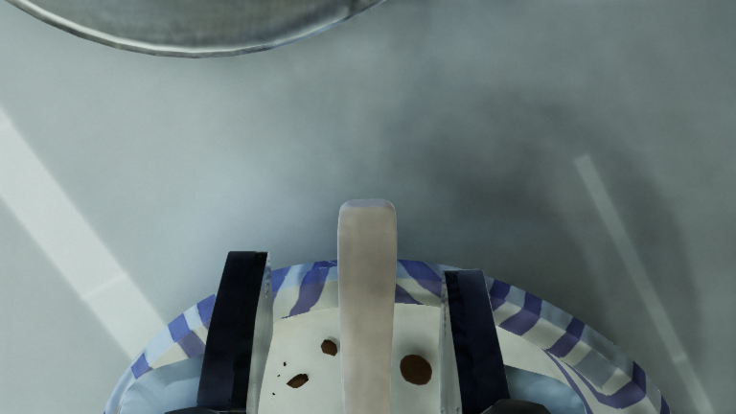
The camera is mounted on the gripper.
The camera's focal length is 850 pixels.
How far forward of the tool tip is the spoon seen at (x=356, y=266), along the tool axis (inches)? About 0.3 in along the axis.
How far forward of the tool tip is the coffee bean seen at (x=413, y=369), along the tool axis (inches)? About 1.4 in along the axis.
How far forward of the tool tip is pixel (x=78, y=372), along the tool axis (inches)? About 1.7 in along the axis.
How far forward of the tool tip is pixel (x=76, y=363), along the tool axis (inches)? About 1.7 in along the axis.
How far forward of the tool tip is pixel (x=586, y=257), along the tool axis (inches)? About 1.9 in along the axis.
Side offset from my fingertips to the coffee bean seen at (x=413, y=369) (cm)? Should be 1.4 cm right.
